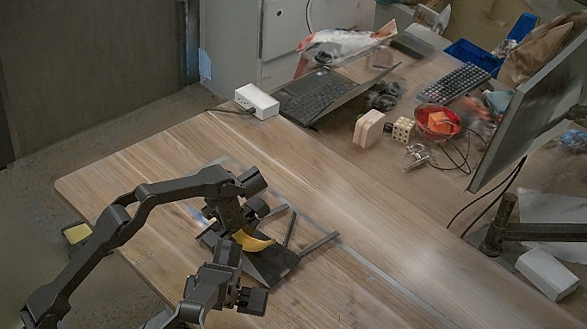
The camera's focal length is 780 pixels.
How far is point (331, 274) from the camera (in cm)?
200.4
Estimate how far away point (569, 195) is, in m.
2.326
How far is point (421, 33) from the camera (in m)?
3.102
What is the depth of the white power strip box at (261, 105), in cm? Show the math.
Real size ~ 15.1 cm
Endpoints: (238, 88), (275, 115)
Apparent size = sqrt((275 - 238)**2 + (115 - 88)**2) = 46 px
Distance = focal length * real size / apparent size = 780 * 15.1 / 46 = 256.0 cm
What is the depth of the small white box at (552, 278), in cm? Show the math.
Real size ~ 14.9 cm
Endpoints: (524, 253), (569, 293)
Apparent size = sqrt((569 - 524)**2 + (293 - 253)**2) = 60 px
Distance = focal length * real size / apparent size = 780 * 14.9 / 60 = 193.7 cm
